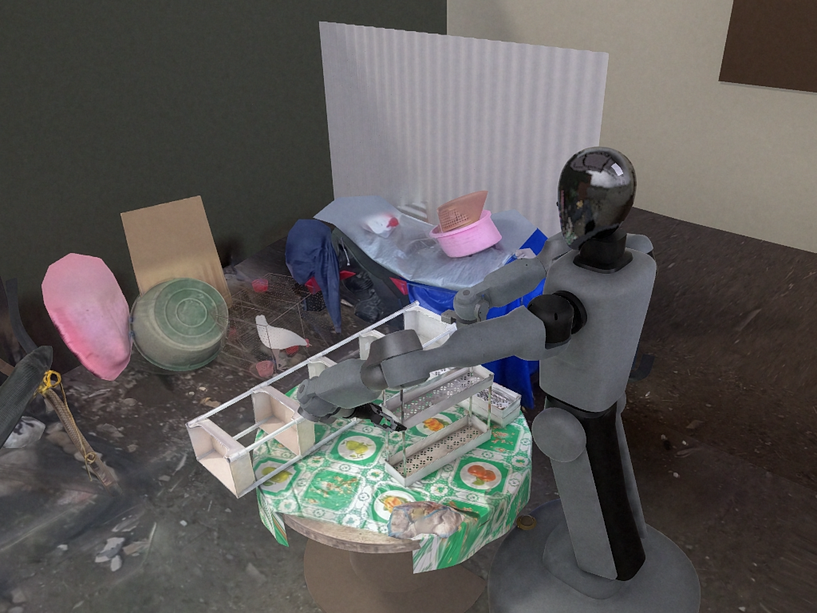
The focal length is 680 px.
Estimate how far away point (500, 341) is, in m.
1.42
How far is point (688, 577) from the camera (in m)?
1.98
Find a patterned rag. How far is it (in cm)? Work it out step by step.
Location: (421, 517)
Edges: (388, 520), (464, 519)
Size in the image = sqrt((464 - 388)^2 + (520 - 519)^2) = 76 px
Actual size ≈ 20.1 cm
Distance from the camera = focal length * actual size / size in the image = 680 * 20.1 / 76 = 179.8 cm
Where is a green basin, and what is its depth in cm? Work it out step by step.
Location: (169, 335)
Edges: (172, 279), (186, 370)
Size in the image = sqrt((186 - 172)^2 + (370 - 279)^2) = 92 px
Actual size ≈ 44.9 cm
Distance from the camera = focal length * actual size / size in the image = 680 * 44.9 / 92 = 331.9 cm
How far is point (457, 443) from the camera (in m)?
2.09
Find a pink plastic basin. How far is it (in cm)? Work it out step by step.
Location: (459, 241)
Edges: (439, 244), (495, 226)
Size in the image = sqrt((495 - 439)^2 + (244 - 226)^2) = 59 px
Actual size ≈ 24.9 cm
Distance from the camera = focal length * actual size / size in the image = 680 * 24.9 / 59 = 287.0 cm
